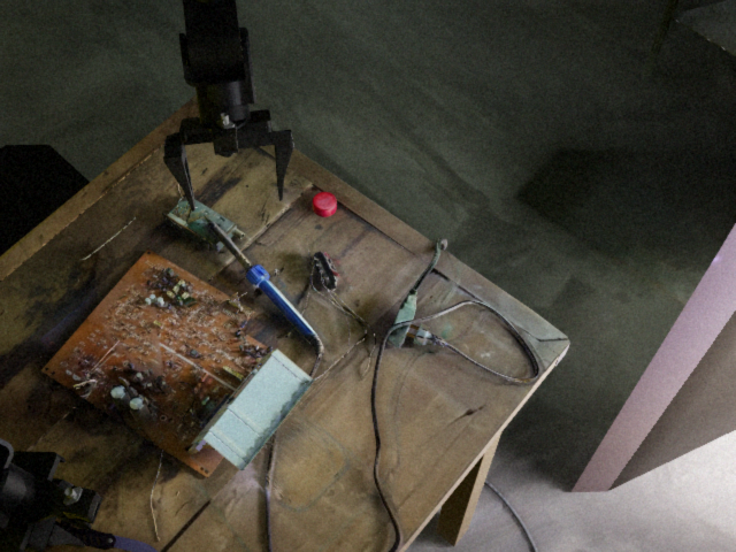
Please compute the straight-line distance between the small electrical plug located at x=422, y=337 and the circuit board located at x=166, y=347.
(1) 37.7 in (2) 6.7 in (3) 21.2 in (4) 11.9 in
Answer: (4)
is the power cord located at x=495, y=312 closer than 90 in to the camera
(1) No (2) Yes
Answer: (2)
Measure the blue soldering iron located at x=253, y=275 to the power cord located at x=495, y=312, straight line.
(1) 11.6 in (2) 19.5 in
Answer: (1)
How far does the camera sit from pixel x=409, y=298?
(1) 98.2 in (2) 45.9 in
Answer: (2)
What's the z-distance of the small electrical plug located at x=422, y=337 from the camera?
(1) 82.8 in (2) 45.0 in
Answer: (2)
I'd like the distance from the camera to pixel x=467, y=508.
(1) 64.1 in (2) 32.4 in (3) 127.1 in (4) 251.9 in
Answer: (1)
The green extension socket located at x=405, y=309 is how far from pixel x=130, y=299?
(1) 26.9 in (2) 55.3 in (3) 113.7 in (4) 13.1 in
Answer: (4)
